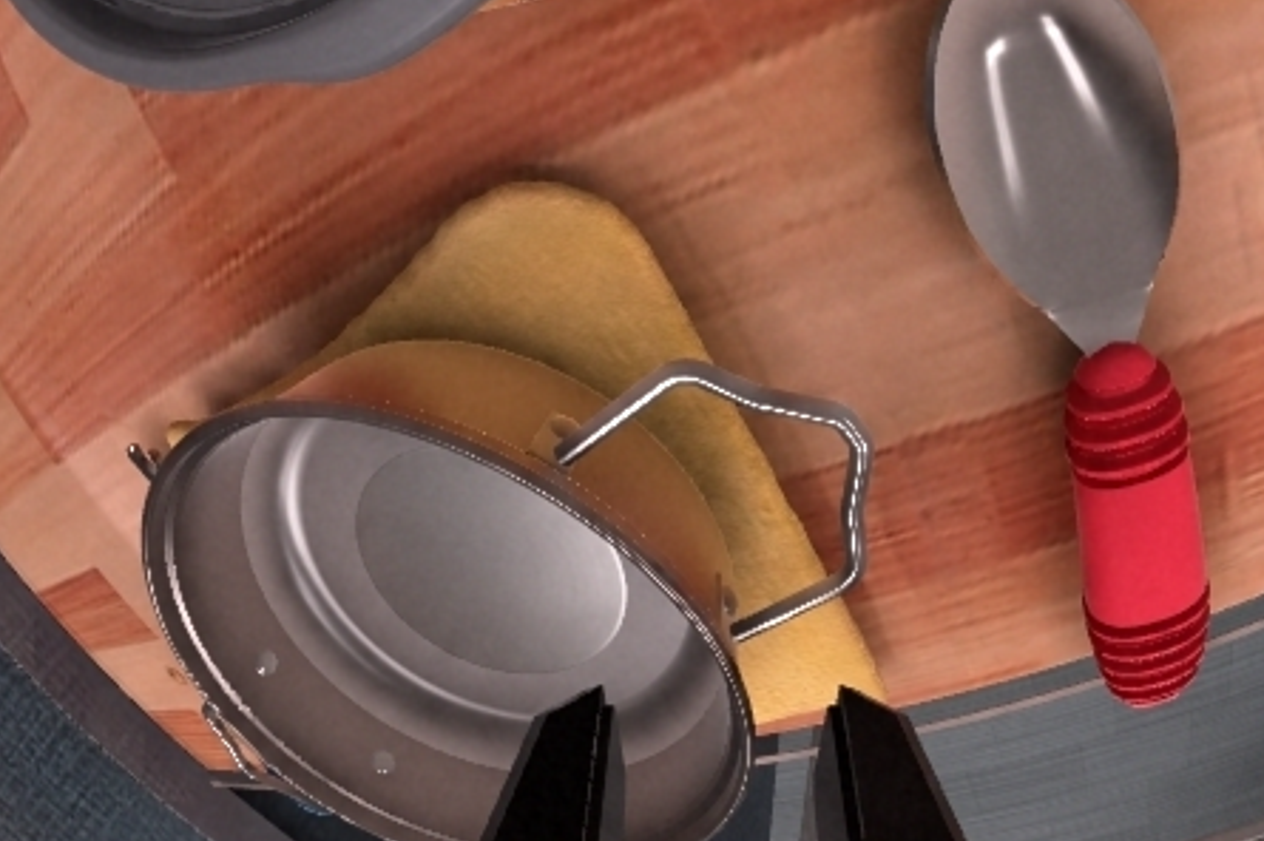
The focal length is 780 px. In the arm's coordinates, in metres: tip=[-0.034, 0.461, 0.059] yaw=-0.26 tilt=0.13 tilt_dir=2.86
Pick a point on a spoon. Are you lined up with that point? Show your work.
Spoon: pixel (1075, 217)
Spot straight below the gripper: (728, 681)
Error right in the image: about 0.043 m
Error up in the image: about 0.067 m
Image right, in the arm's axes = (cos(yaw), sin(yaw)) = (cos(-0.26), sin(-0.26)) = (0.966, -0.257)
Image up, in the arm's axes = (-sin(yaw), cos(yaw)) = (0.257, 0.966)
Move = error right * image right + error up * image up = 0.043 * (0.966, -0.257) + 0.067 * (0.257, 0.966) = (0.059, 0.054) m
Target = tip + move = (-0.034, 0.461) + (0.059, 0.054) = (0.025, 0.515) m
Length of the move = sqrt(0.059^2 + 0.054^2) = 0.080 m
Lined up (within 0.02 m)? 0.080 >= 0.02, so no
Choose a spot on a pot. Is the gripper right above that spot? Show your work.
Pot: pixel (399, 629)
Spot straight below the gripper: (728, 681)
Error right in the image: about -0.067 m
Error up in the image: about -0.019 m (measured parallel to the ground, though from here the point appears above the landing spot)
Image right, in the arm's axes = (cos(yaw), sin(yaw)) = (cos(-0.26), sin(-0.26)) = (0.966, -0.257)
Image up, in the arm's axes = (-sin(yaw), cos(yaw)) = (0.257, 0.966)
Move = error right * image right + error up * image up = -0.067 * (0.966, -0.257) + (-0.019) * (0.257, 0.966) = (-0.070, -0.001) m
Target = tip + move = (-0.034, 0.461) + (-0.070, -0.001) = (-0.104, 0.460) m
Length of the move = sqrt((-0.070)^2 + (-0.001)^2) = 0.070 m
Lined up (within 0.02 m)? 0.070 >= 0.02, so no
